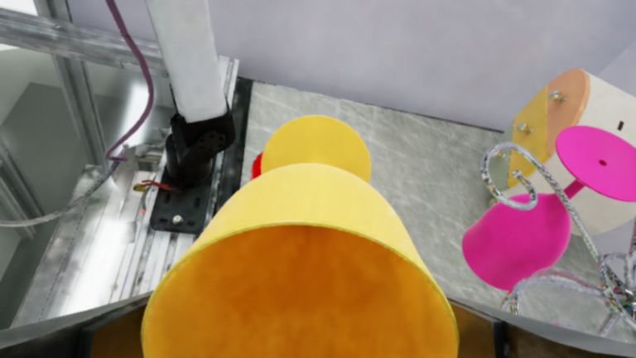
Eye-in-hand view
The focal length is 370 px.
Operator: I want to know how far the silver wine glass rack at <628, 289> is from the camera.
Robot: 23.4 cm.
Operator: Judging by depth only, is the spot at pixel <338, 346> nearer to the viewer than the cable at <37, 220>? (yes/no)
Robot: Yes.
Operator: Guess how far the spot at pixel <464, 162> is from the lens.
Robot: 77.3 cm.
